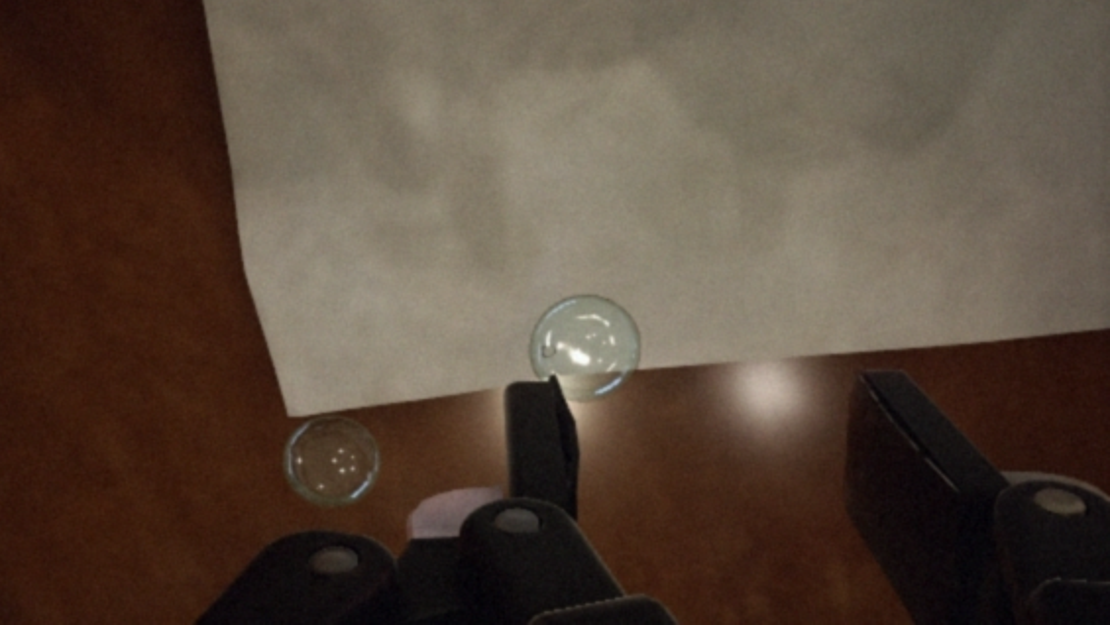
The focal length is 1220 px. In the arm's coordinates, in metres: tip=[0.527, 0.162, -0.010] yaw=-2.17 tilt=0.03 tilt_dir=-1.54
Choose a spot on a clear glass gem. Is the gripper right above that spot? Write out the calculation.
Clear glass gem: pixel (594, 346)
Going straight down, the gripper lands at: (642, 322)
Error right in the image ≈ -0.010 m
Error up in the image ≈ -0.001 m
Image right, in the arm's axes = (cos(yaw), sin(yaw)) = (cos(-2.17), sin(-2.17)) = (-0.564, -0.826)
Image up, in the arm's axes = (-sin(yaw), cos(yaw)) = (0.826, -0.564)
Move = error right × image right + error up × image up = -0.010 × (-0.564, -0.826) + (-0.001) × (0.826, -0.564) = (0.005, 0.009) m
New position = tip + move = (0.527, 0.162) + (0.005, 0.009) = (0.532, 0.171) m
Length of the move = √(0.005² + 0.009²) = 0.010 m
Lined up (within 0.02 m)? 0.010 < 0.02, so yes
